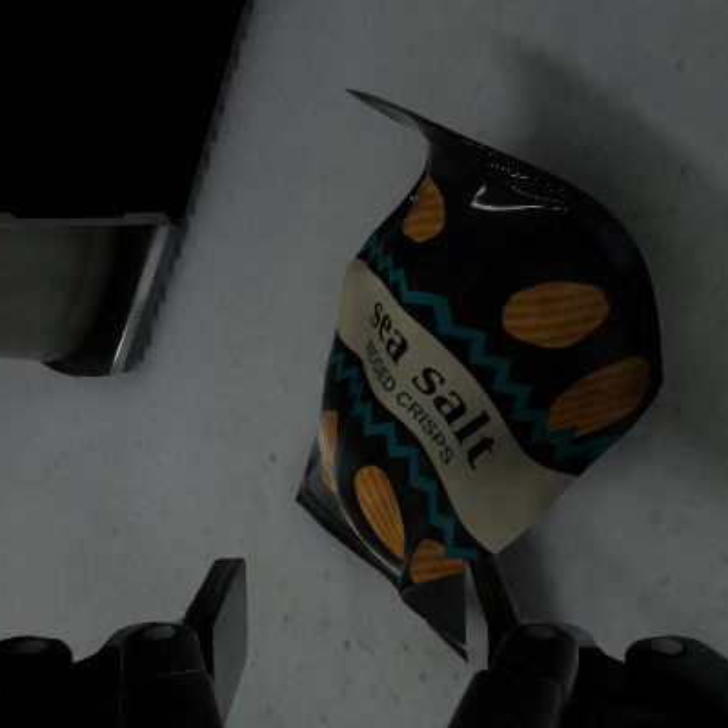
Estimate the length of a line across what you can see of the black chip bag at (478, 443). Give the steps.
Physical span ≈ 13.1 cm
Edges: (453, 649), (514, 156)
Span in pixels = √((514 - 453)² + (649 - 156)²) = 497 px
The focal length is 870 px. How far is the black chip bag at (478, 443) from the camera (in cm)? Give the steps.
Distance = focal length · physical span / span in pixels = 870 · 13.1 / 497 = 22.9 cm
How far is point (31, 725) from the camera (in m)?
0.128
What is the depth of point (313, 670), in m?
0.335
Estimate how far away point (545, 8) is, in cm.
26.9
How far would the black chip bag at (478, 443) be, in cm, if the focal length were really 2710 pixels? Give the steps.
Distance = focal length · physical span / span in pixels = 2710 · 13.1 / 497 = 71.4 cm
